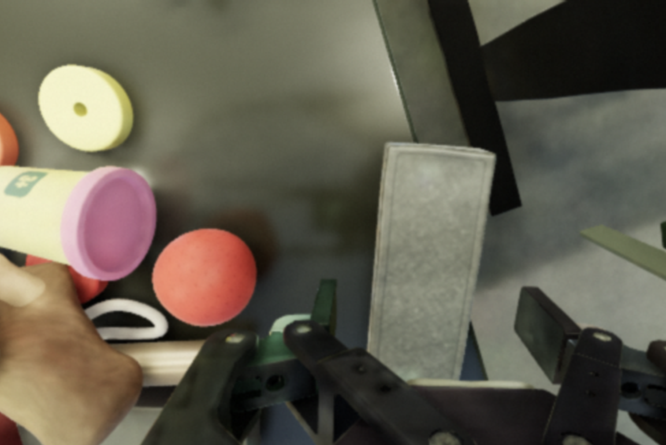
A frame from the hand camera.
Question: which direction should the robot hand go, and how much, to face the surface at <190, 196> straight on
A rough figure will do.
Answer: left: 12cm and up: 4cm

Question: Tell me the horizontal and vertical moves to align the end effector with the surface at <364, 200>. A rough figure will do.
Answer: left: 3cm and up: 3cm

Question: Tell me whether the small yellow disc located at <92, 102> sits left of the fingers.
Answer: yes

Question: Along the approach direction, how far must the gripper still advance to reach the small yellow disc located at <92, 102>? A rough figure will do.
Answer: approx. 3cm

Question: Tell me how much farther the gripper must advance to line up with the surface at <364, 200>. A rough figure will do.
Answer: approx. 4cm

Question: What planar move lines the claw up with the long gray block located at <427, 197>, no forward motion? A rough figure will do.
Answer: right: 0cm and up: 4cm

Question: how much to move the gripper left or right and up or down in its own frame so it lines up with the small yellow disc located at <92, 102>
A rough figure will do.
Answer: left: 15cm and up: 8cm

